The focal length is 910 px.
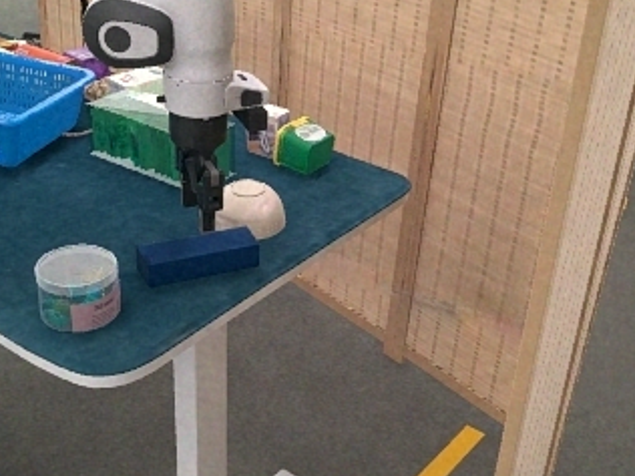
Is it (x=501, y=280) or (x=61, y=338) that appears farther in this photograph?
(x=501, y=280)

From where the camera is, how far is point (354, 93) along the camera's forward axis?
2.204 metres

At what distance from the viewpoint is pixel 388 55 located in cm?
208.3

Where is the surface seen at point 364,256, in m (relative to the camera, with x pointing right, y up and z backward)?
(0.123, -0.047, -2.357)

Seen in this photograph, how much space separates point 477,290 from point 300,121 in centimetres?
73.9

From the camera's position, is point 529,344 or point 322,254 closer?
point 529,344

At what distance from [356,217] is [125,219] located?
0.356 meters

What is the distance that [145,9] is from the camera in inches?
40.96

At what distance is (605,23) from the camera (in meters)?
0.637

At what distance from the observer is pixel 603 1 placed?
623 mm

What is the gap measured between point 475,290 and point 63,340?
1.184 metres

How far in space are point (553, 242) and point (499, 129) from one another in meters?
1.217

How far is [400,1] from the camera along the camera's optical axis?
200.8 centimetres

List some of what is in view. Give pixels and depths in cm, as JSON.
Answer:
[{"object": "round plastic container", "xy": [59, 310], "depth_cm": 111.5}, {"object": "green container", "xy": [306, 139], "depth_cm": 151.5}, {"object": "blue basket", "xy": [17, 141], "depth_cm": 147.9}]

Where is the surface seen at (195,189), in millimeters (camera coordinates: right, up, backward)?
(-156, 62, -1166)

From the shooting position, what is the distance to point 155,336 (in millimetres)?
1135

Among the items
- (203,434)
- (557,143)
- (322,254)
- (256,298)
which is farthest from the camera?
(557,143)

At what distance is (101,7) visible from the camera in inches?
40.97
